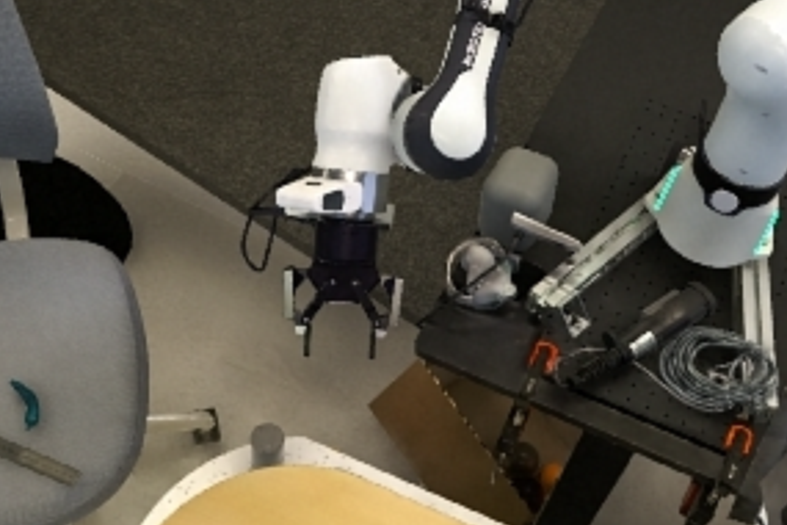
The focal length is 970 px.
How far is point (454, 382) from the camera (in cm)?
205.2
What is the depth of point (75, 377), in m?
1.382
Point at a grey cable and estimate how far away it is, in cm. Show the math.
Position in the image: (722, 402)
Endpoints: (681, 403), (735, 334)
Span in the image = √((735 - 681)² + (403 - 334)²) = 88 px
Actual span ≈ 12.0 cm
Depth = focal length × actual span / span in the image = 970 × 12.0 / 88 = 132.3 cm
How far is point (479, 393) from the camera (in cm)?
204.7
